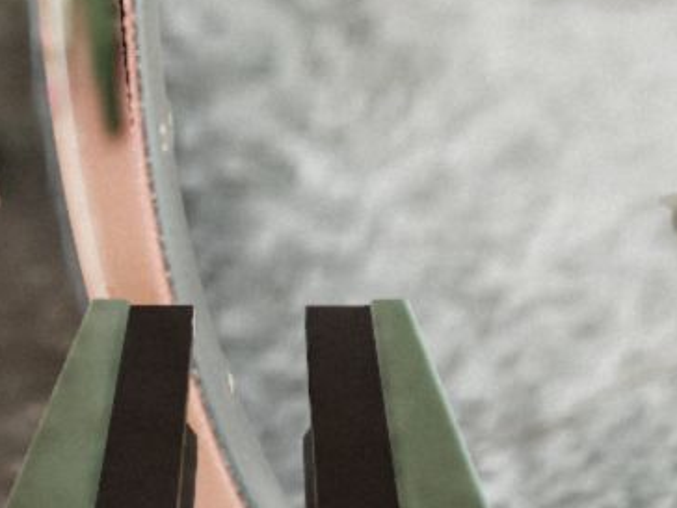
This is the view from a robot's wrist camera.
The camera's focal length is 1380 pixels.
measured depth of the point at 402,507	127 millimeters
viewer distance to the point at 322,352	151 millimeters
lens-to-point at 188,451 distance	163 millimeters
true distance the point at 12,503 to the point at 421,399	43 millimeters
